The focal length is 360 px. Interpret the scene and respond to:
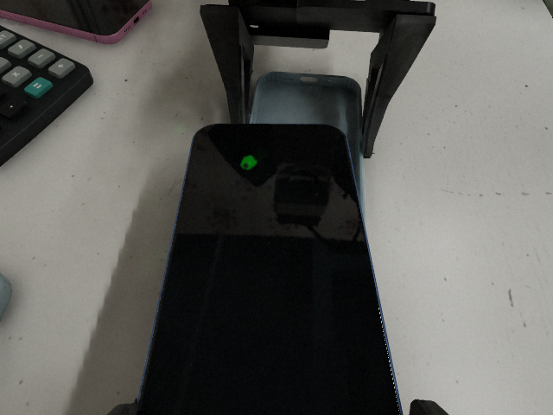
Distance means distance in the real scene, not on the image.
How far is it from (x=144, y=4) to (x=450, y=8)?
289 millimetres

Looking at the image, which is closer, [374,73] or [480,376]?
[480,376]

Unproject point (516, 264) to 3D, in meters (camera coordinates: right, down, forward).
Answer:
(0.136, 0.032, 0.202)

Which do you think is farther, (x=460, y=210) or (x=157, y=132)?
(x=157, y=132)

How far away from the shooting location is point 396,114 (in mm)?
263

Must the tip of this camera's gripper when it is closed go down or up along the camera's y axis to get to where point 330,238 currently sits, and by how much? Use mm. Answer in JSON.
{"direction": "up", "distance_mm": 41}

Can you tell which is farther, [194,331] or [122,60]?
[122,60]

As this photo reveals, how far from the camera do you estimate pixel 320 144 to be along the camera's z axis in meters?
0.160

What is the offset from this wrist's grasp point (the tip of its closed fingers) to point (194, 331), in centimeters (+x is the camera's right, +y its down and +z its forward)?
(-2.3, -1.5, 1.5)

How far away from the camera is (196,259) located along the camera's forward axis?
0.402ft

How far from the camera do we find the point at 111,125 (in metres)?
0.241

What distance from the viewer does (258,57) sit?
0.954 ft

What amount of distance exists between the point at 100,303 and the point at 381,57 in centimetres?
20.4

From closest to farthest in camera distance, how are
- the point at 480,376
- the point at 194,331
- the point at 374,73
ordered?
the point at 194,331 < the point at 480,376 < the point at 374,73

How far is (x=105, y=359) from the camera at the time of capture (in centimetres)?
16.4

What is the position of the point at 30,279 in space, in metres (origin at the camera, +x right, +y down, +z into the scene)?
(-0.125, 0.037, 0.182)

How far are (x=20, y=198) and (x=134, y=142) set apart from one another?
0.237ft

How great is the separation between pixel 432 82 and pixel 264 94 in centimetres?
13.8

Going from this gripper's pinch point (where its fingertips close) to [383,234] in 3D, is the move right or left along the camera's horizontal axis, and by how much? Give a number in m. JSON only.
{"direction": "right", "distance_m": 0.064}

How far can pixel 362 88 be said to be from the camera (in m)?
0.277

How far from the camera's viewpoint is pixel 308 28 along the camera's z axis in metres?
0.229

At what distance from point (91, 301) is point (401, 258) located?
6.50 inches

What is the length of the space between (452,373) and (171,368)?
13.6 centimetres

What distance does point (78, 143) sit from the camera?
0.231m

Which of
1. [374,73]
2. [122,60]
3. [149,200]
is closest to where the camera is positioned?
[149,200]

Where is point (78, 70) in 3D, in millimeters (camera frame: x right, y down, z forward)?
(-140, -97, 252)

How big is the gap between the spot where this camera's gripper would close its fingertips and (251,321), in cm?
2.5
